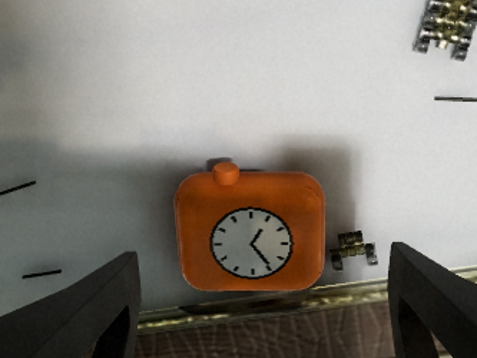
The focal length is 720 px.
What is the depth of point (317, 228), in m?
0.19
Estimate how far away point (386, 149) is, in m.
0.20
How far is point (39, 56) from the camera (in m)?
0.18
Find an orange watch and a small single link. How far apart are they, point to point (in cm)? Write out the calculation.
Orange watch: pixel (264, 219), depth ≈ 19.1 cm
Small single link: pixel (357, 244), depth ≈ 20.6 cm
Gap in the image plane ≈ 2.8 cm
Depth gap = 20.6 - 19.1 = 1.5 cm
Straight-line distance = √(gap in the image plane² + depth gap²) = √(2.8² + 1.5²) = 3.2 cm
